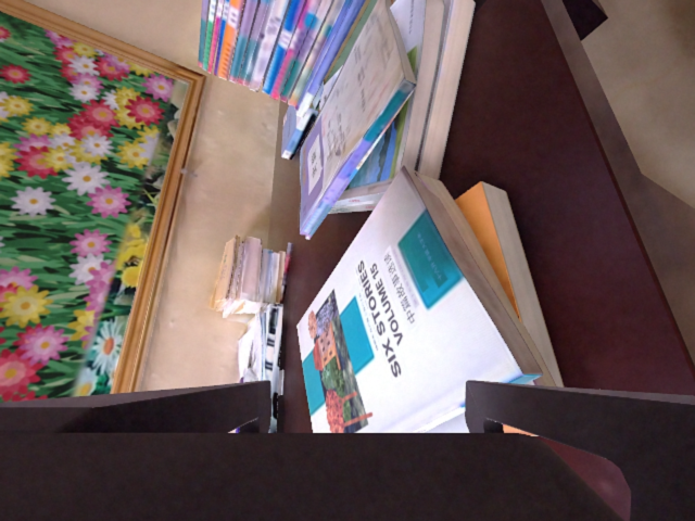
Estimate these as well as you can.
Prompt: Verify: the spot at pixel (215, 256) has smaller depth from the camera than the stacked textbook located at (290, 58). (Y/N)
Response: N

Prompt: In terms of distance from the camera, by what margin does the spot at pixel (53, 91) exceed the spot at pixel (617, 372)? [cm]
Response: 64 cm

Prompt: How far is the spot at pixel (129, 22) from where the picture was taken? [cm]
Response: 100 cm

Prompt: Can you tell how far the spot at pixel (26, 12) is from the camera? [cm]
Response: 84 cm

